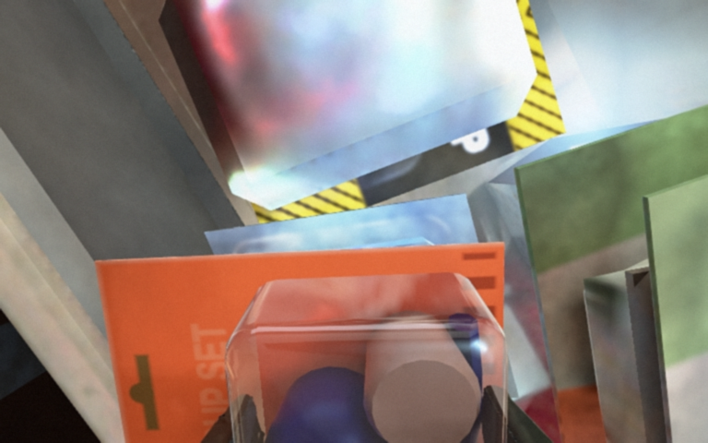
point (292, 26) depth: 78 mm
shallower of point (149, 302) and point (565, 260): point (149, 302)
distance between point (565, 260) and point (149, 302): 144 mm
more remote of point (598, 378) and point (481, 91): point (598, 378)
distance point (598, 378) to point (481, 91): 107 mm
lens-to-point (197, 382) distance: 105 mm
